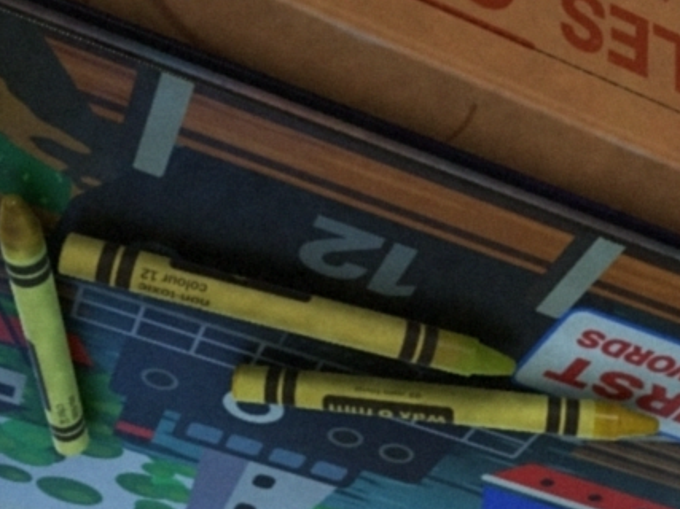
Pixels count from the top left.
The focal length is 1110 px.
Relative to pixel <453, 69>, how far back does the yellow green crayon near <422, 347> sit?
3.4 cm.

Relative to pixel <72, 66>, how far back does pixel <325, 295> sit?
3.6 cm.

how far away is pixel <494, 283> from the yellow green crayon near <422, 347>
2.0 cm.

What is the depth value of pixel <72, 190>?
20.9 cm.

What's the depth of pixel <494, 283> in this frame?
21.0 cm.

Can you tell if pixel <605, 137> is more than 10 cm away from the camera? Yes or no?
Yes.

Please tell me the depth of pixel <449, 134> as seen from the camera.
19.4 cm.

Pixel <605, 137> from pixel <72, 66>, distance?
9.0 cm.

